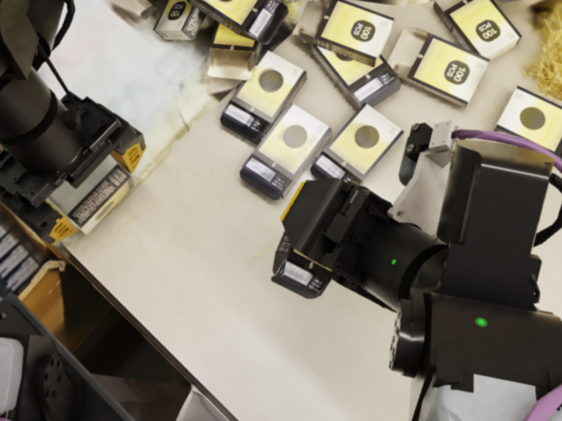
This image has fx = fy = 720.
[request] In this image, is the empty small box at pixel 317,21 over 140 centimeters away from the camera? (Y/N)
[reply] N.
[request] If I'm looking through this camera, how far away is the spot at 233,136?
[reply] 73.5 centimeters.
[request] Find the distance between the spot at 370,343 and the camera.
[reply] 67.3 centimeters.
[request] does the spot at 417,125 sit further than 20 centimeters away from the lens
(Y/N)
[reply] Y.
